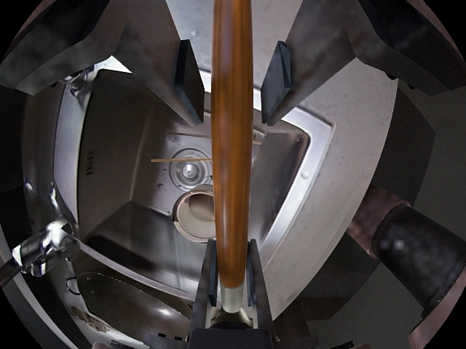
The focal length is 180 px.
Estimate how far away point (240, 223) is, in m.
0.095
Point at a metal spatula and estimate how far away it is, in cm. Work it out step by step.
Position in the image: (237, 169)
Edge pixels: (212, 164), (251, 164)
Apparent size = 251 - 212 = 39 px
Real size ≈ 2.0 cm
Depth = focal length * real size / apparent size = 180 * 2.0 / 39 = 9.2 cm
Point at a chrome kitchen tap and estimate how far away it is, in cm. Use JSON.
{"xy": [52, 239], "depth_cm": 17.2}
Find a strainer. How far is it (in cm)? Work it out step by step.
Position in the image: (196, 171)
Edge pixels: (173, 173), (206, 173)
Apparent size = 206 - 173 = 33 px
Real size ≈ 8.2 cm
Depth = focal length * real size / apparent size = 180 * 8.2 / 33 = 44.7 cm
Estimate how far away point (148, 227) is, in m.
0.380
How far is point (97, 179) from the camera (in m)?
0.272
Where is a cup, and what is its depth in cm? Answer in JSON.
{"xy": [207, 187], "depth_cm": 38.2}
